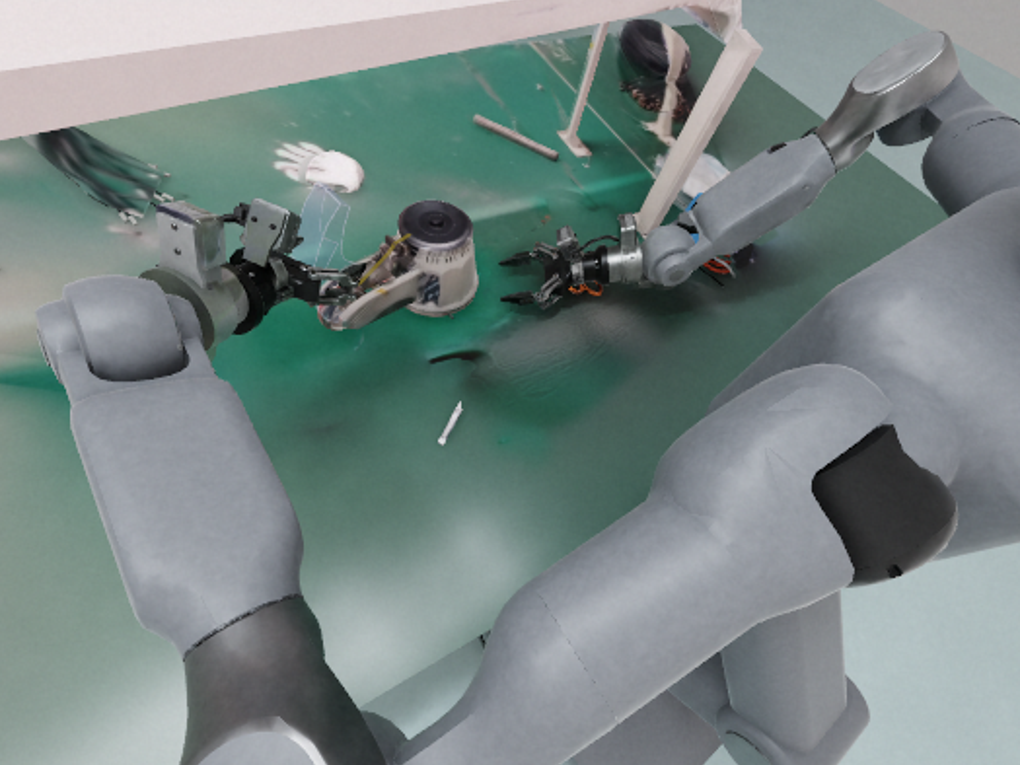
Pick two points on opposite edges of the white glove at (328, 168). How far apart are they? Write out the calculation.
Actual span ≈ 11.5 cm
Edge pixels: (309, 162), (363, 180)
Apparent span = √((363 − 309)² + (180 − 162)²) = 57 px
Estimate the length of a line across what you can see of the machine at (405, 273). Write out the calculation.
Actual span ≈ 15.2 cm
Edge pixels: (399, 214), (409, 309)
Apparent span = √((409 − 399)² + (309 − 214)²) = 96 px
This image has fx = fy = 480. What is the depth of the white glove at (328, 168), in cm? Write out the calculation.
Distance from the camera = focal length × actual span ÷ apparent span = 480 × 11.5 ÷ 57 = 96.8 cm
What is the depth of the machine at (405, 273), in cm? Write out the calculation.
Distance from the camera = focal length × actual span ÷ apparent span = 480 × 15.2 ÷ 96 = 76.0 cm
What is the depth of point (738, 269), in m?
1.053
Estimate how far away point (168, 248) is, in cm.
38.6
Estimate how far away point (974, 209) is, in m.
0.379
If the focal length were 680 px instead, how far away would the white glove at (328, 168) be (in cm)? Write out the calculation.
Distance from the camera = focal length × actual span ÷ apparent span = 680 × 11.5 ÷ 57 = 137.2 cm
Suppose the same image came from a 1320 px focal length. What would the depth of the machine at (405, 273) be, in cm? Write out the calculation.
Distance from the camera = focal length × actual span ÷ apparent span = 1320 × 15.2 ÷ 96 = 209.0 cm
